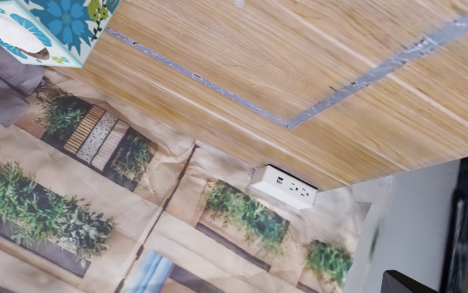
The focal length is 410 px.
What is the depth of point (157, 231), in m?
0.848
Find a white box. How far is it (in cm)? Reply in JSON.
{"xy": [274, 186], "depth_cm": 91.6}
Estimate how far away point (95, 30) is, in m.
0.512
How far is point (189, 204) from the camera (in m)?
0.886
